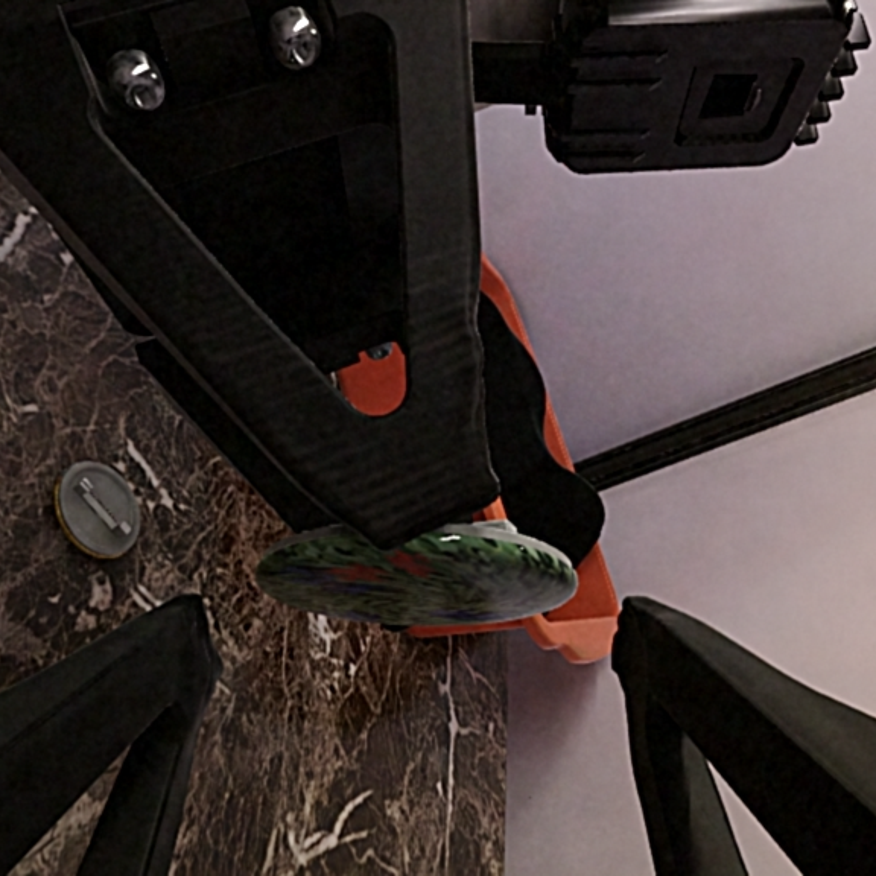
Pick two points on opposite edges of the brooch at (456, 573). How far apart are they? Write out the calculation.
True size ≈ 4.0 cm
Edges: (255, 580), (573, 569)
Size in pixels = √((573 - 255)² + (580 - 569)²) = 318 px
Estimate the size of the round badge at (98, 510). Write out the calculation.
True size ≈ 4.3 cm
Edges: (61, 473), (132, 544)
Size in pixels = √((132 - 61)² + (544 - 473)²) = 100 px
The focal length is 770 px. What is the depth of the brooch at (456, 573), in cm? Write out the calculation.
Distance = focal length · true size / size in pixels = 770 · 4.0 / 318 = 9.7 cm
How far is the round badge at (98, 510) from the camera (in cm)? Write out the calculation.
Distance = focal length · true size / size in pixels = 770 · 4.3 / 100 = 33.1 cm
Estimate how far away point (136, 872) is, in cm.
8.3
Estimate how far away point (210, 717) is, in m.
0.347
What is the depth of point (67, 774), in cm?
6.6
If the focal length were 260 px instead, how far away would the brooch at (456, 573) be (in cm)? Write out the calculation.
Distance = focal length · true size / size in pixels = 260 · 4.0 / 318 = 3.3 cm
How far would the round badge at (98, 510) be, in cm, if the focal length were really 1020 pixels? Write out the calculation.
Distance = focal length · true size / size in pixels = 1020 · 4.3 / 100 = 43.9 cm
